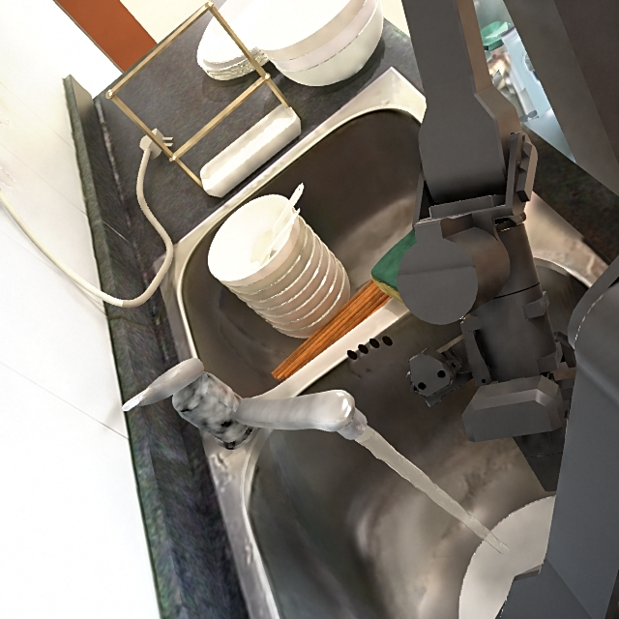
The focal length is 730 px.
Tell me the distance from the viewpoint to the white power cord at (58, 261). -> 75.8 centimetres
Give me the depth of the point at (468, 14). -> 50.8 centimetres
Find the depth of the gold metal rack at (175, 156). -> 87.6 centimetres
